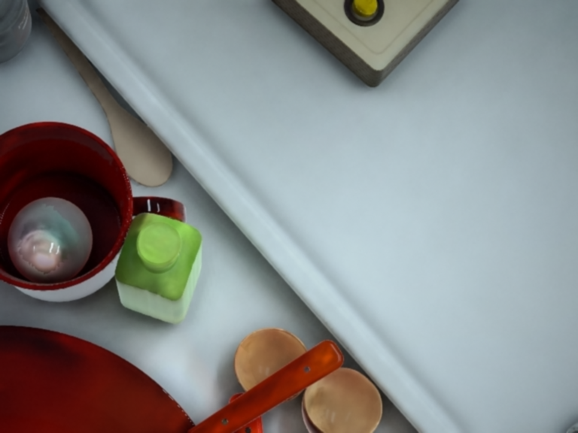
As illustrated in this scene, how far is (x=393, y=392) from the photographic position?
790 millimetres

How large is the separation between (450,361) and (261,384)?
115 mm

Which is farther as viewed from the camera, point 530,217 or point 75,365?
point 530,217

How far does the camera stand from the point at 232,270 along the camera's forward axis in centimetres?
83.0

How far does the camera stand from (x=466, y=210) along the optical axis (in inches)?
33.19

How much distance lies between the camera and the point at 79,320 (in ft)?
2.681

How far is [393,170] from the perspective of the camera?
845mm

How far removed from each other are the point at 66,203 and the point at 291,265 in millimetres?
128

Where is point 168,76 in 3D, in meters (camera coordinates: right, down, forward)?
(-0.071, -0.082, 0.847)

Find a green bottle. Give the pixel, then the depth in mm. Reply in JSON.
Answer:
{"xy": [150, 261], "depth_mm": 706}

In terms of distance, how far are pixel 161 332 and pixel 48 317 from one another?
0.064 metres

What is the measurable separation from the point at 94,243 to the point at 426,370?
0.202 m

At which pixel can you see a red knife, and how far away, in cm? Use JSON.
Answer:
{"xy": [249, 407], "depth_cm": 77.8}

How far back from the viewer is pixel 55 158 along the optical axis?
0.806m

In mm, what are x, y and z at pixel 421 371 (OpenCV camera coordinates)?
(75, 88, 820)

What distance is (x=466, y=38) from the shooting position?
0.867 m

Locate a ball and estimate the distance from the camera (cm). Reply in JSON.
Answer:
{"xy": [49, 237], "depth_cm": 76.5}

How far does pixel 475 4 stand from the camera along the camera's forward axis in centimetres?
87.2
